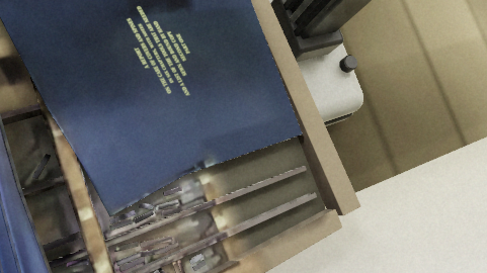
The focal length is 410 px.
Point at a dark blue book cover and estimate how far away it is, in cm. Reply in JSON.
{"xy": [146, 31], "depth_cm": 41.8}
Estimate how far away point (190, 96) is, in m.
0.416
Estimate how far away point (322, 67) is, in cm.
103.1
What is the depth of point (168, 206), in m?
0.388
